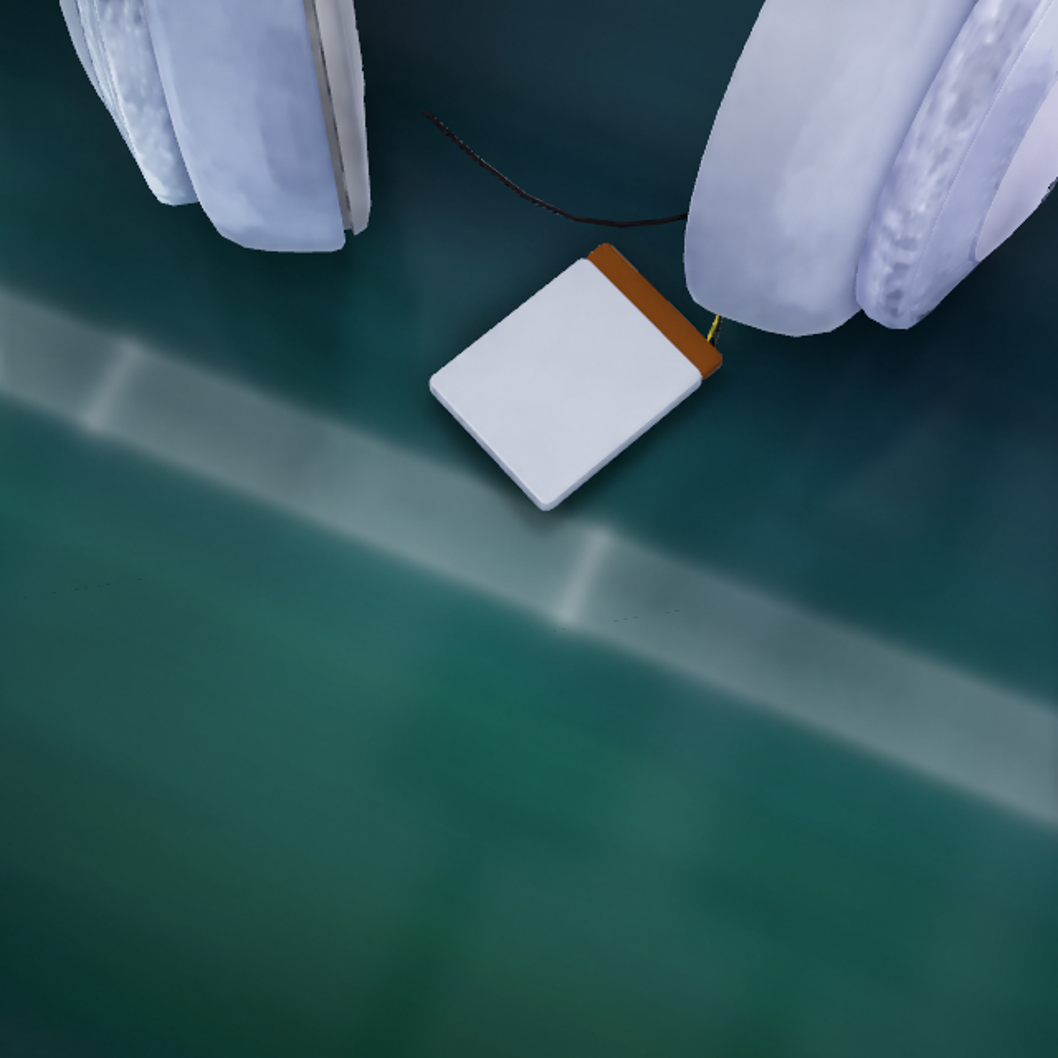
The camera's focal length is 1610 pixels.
Determine the distance from the white cat ear headphones at (824,164) to the white battery pack at (609,381). Report lengths in centimeters.

7.1cm.

width check, the white battery pack vs 9.4cm: is it wider
Write 1 for yes and 0 for no.

0

Now determine: the white cat ear headphones at (824,164) or the white battery pack, which is farther from the camera?

The white battery pack.

